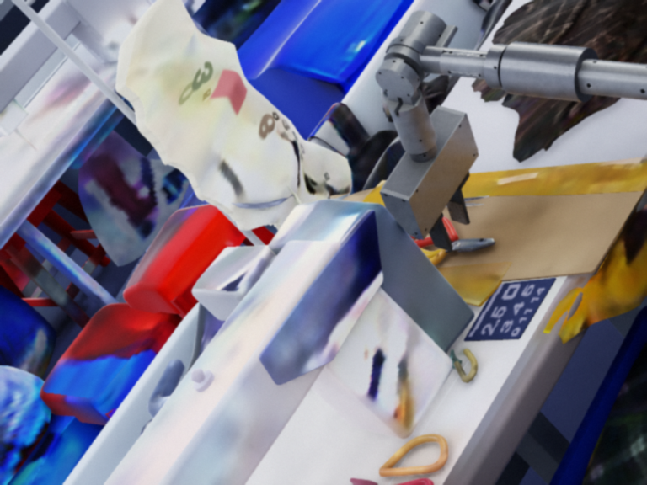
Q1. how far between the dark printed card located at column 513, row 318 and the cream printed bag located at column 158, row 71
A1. 58 centimetres

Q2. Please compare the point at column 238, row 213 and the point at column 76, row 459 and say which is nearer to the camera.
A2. the point at column 238, row 213

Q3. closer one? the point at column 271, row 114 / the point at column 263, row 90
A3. the point at column 271, row 114

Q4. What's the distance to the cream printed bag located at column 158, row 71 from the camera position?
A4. 193 centimetres

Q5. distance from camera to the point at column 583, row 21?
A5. 216 centimetres

